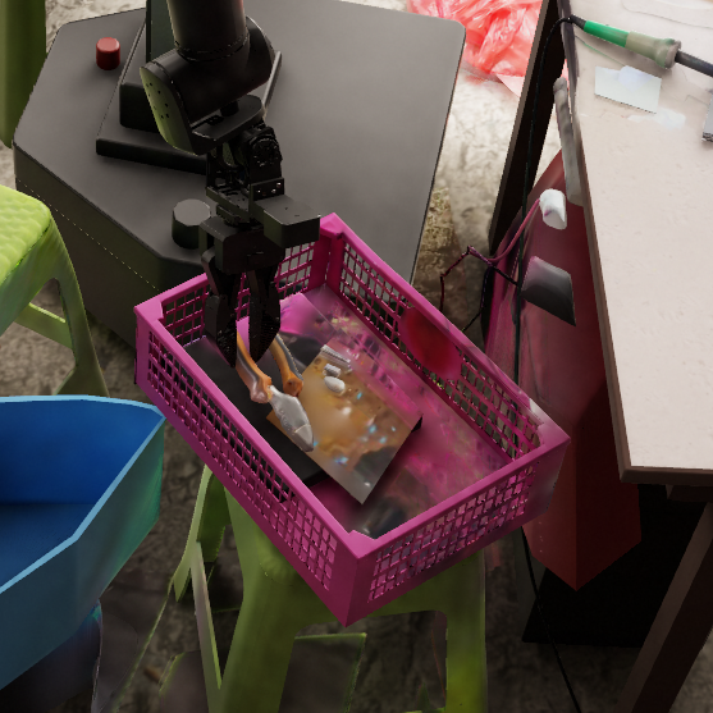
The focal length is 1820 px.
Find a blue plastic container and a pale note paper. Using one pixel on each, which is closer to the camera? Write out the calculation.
Blue plastic container: at (56, 516), depth ≈ 232.0 cm
Pale note paper: at (613, 86), depth ≈ 194.8 cm
Compare the depths: 194.8 < 232.0
Answer: pale note paper
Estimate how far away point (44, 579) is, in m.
2.053
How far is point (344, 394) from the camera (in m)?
2.064
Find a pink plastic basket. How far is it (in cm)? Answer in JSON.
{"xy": [412, 511], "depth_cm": 198.8}
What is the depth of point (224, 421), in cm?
204.8
